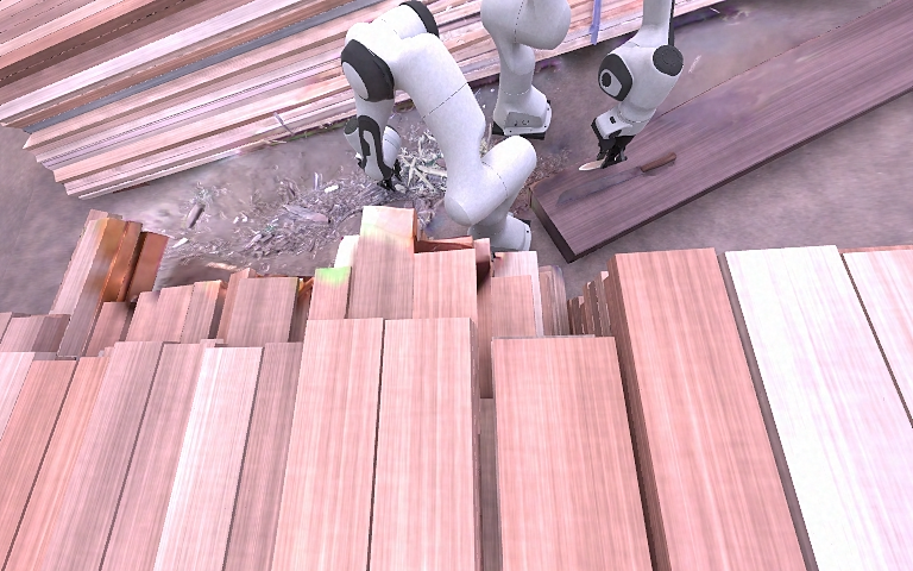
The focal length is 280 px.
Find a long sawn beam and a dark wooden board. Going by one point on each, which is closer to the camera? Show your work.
Long sawn beam: pixel (342, 457), depth ~ 36.3 cm
Dark wooden board: pixel (830, 67), depth ~ 90.7 cm
Comparison: 36.3 < 90.7
Answer: long sawn beam
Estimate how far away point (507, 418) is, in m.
0.371
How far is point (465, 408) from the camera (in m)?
0.355
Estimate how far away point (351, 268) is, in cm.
59.8
